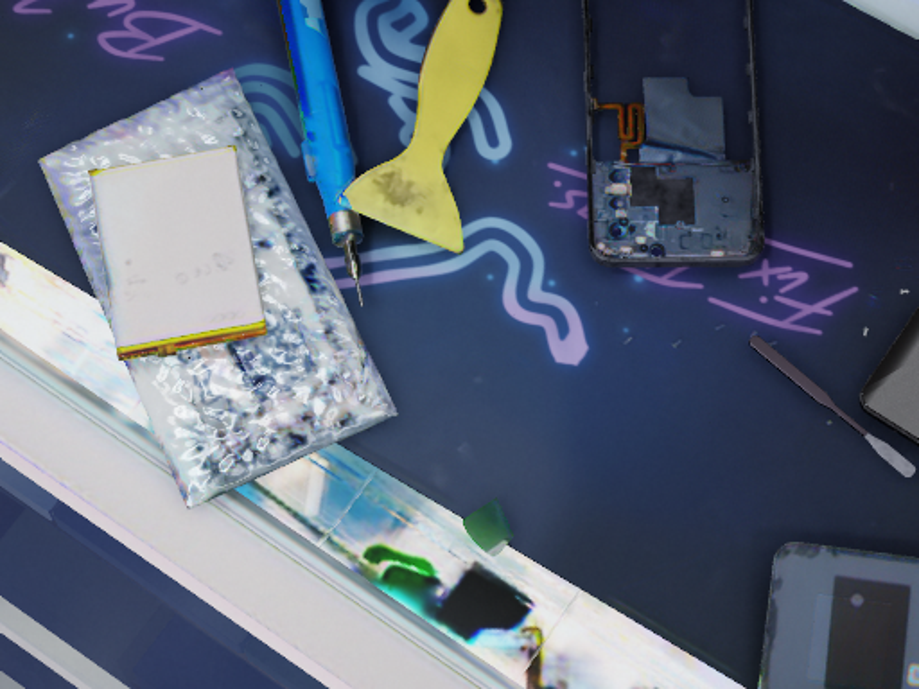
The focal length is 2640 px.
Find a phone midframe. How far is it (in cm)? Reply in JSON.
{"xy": [661, 187], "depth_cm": 115.1}
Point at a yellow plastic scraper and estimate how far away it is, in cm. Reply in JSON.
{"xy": [449, 87], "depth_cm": 116.5}
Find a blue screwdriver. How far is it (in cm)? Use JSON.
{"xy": [325, 108], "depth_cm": 114.8}
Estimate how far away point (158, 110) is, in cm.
116.6
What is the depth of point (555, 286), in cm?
113.8
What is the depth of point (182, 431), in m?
1.108
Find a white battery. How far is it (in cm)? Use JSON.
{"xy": [151, 228], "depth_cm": 113.6}
